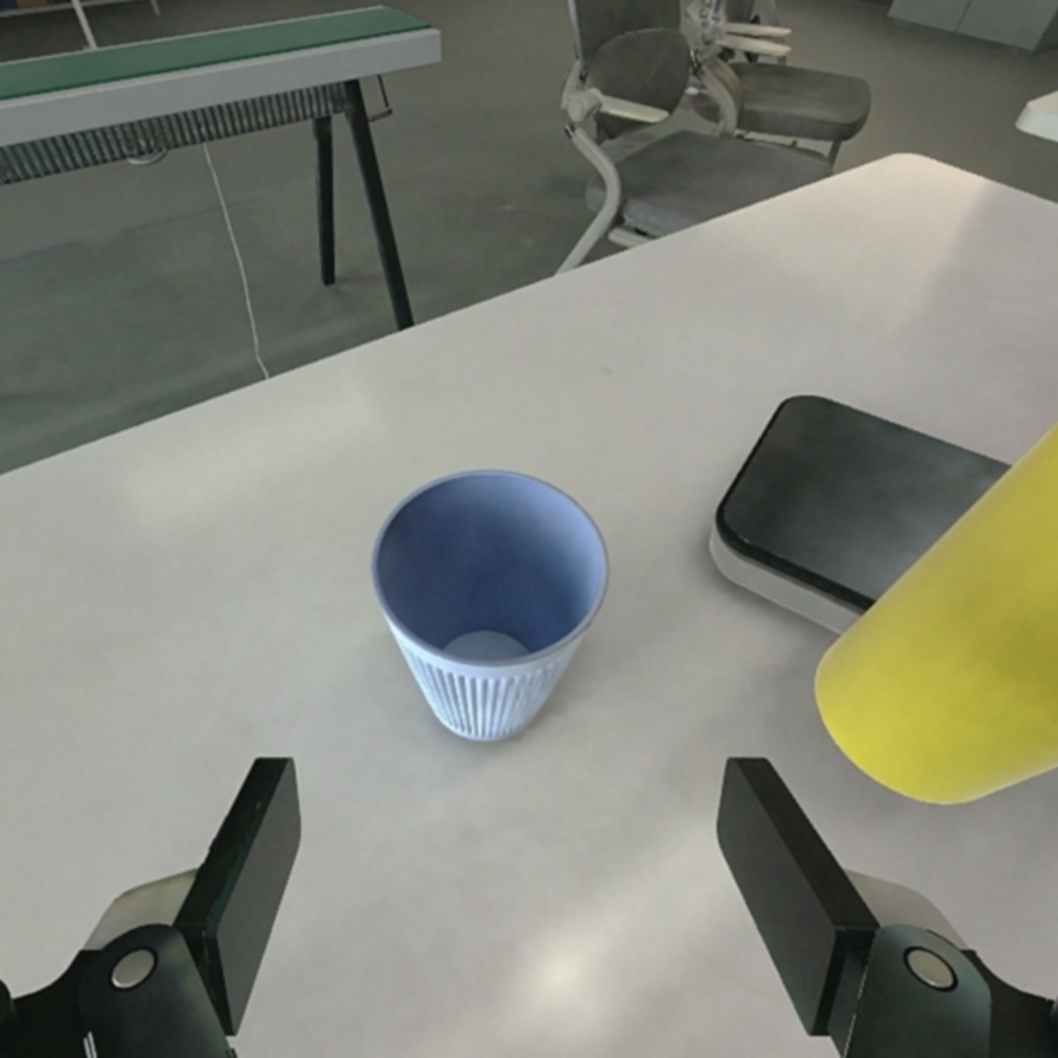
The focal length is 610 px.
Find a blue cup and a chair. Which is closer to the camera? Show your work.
Blue cup: pixel (496, 563), depth ≈ 27.1 cm
Chair: pixel (705, 174), depth ≈ 135.2 cm
Compare the depths: 27.1 < 135.2
Closer to the camera: blue cup
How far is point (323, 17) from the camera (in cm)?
130.0
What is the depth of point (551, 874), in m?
0.24
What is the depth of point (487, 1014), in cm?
21.4
